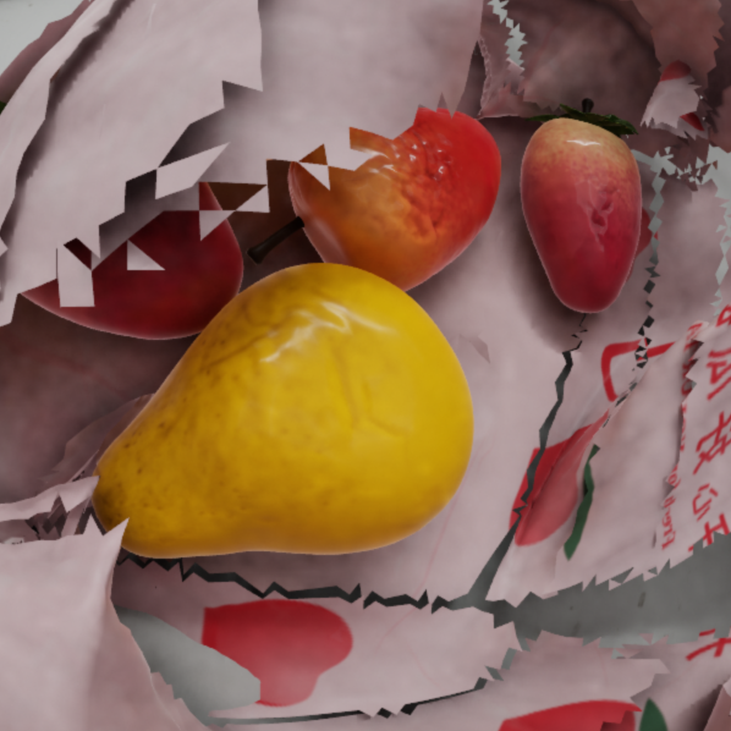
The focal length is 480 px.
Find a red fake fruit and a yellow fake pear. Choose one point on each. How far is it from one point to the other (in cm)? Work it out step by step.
Red fake fruit: pixel (582, 164), depth ≈ 14.3 cm
Yellow fake pear: pixel (368, 377), depth ≈ 8.6 cm
Gap in the image plane ≈ 9.7 cm
Depth gap = 14.3 − 8.6 = 5.7 cm
Straight-line distance = √(gap in the image plane² + depth gap²) = √(9.7² + 5.7²) = 11.3 cm
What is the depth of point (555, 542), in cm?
12.4
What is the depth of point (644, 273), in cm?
18.1
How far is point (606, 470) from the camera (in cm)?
11.5
